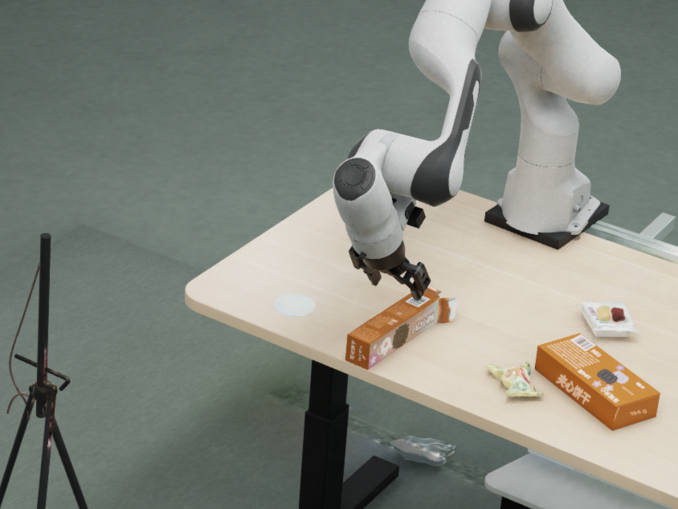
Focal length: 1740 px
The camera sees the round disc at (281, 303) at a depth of 10.3 ft.
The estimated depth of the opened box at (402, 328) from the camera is 9.9 ft.
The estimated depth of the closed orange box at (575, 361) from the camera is 9.7 ft.
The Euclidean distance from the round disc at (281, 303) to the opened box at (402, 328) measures 0.8 ft.
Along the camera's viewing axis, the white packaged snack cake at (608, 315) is 10.3 ft out.
